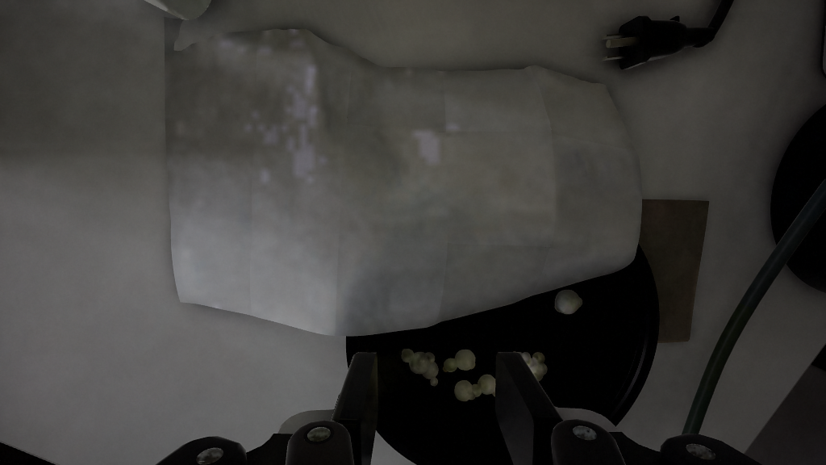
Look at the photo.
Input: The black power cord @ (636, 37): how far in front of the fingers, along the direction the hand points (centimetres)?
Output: 13.7
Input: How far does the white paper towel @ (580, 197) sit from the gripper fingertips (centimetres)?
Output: 13.1
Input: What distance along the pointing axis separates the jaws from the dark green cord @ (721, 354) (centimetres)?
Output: 13.1
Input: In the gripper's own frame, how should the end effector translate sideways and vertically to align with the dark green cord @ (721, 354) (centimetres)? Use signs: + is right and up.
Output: +19.7, -5.5
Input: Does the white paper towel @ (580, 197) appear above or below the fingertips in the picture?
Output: above
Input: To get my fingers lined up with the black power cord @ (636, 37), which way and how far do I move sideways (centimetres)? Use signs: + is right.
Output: +12.8
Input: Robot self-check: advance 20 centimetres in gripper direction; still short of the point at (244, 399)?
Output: no
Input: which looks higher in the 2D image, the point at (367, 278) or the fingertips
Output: the point at (367, 278)
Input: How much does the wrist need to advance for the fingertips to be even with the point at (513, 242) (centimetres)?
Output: 8.7
